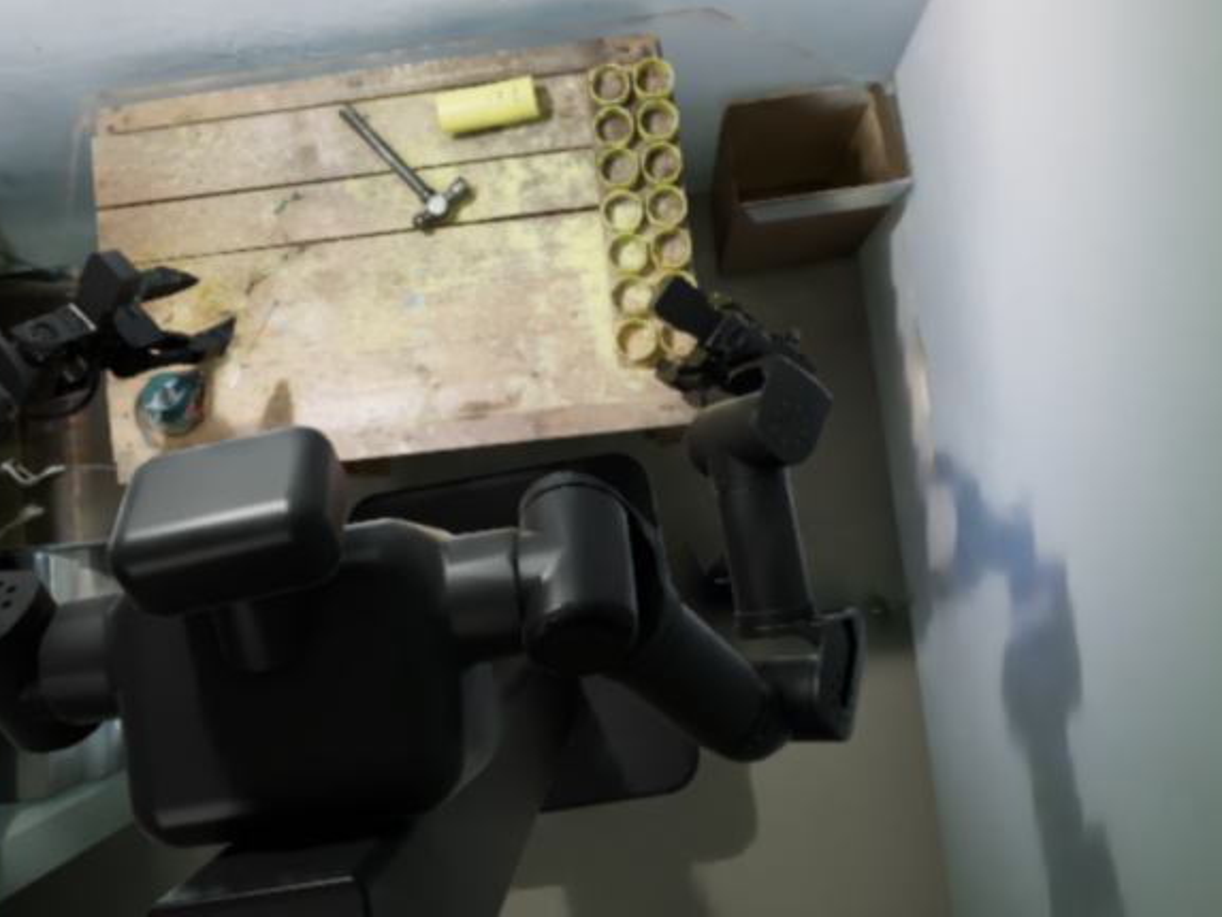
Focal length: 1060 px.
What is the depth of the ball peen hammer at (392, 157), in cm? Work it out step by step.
True size ≈ 21.0 cm
Endpoints: (344, 108), (450, 215)
Size in pixels = √((450 − 344)² + (215 − 108)²) = 151 px
Distance = focal length × true size ÷ size in pixels = 1060 × 21.0 ÷ 151 = 147.4 cm
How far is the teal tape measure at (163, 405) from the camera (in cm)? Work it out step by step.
True size ≈ 11.2 cm
Endpoints: (136, 424), (204, 377)
Size in pixels = √((204 − 136)² + (424 − 377)²) = 83 px
Distance = focal length × true size ÷ size in pixels = 1060 × 11.2 ÷ 83 = 143.0 cm
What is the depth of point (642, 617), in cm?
82.3
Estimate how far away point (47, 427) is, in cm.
237.3
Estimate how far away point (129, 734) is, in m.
0.78
